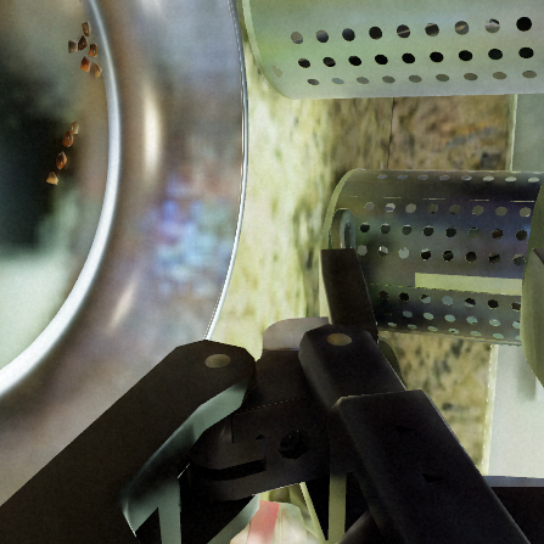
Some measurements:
What would it take, sideways and vertically, for the arm to point at point column 313, row 40? Answer in a sentence.
=> To center point column 313, row 40 on the tool axis, the gripper moves 0.7 inches to the left and 0.3 inches up.
How much more forward travel do the fingers need to be level with point column 313, row 40? Answer in a sentence.
=> In the pointing direction, the distance still to close between the jaws and point column 313, row 40 is 11.8 inches.
